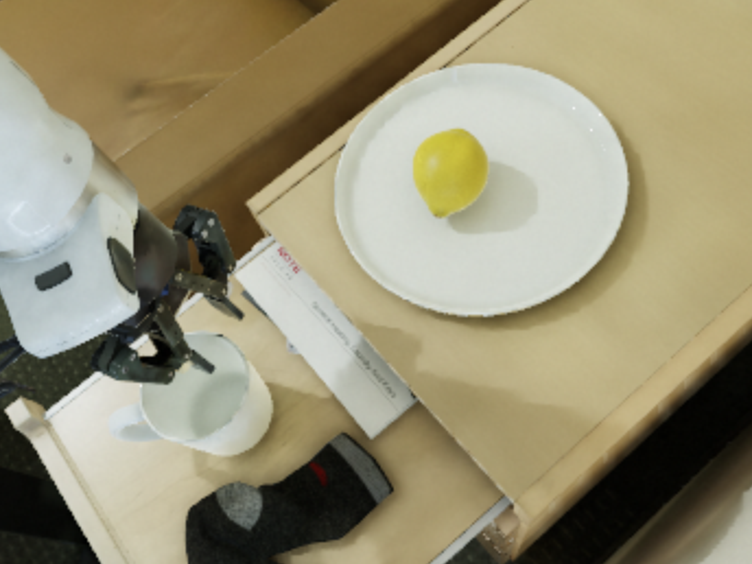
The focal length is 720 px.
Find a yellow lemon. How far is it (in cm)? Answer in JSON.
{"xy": [444, 169], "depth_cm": 60.3}
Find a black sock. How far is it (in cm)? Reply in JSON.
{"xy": [331, 486], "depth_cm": 61.0}
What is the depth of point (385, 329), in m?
0.630
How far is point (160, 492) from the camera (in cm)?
64.3
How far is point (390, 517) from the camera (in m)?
0.603
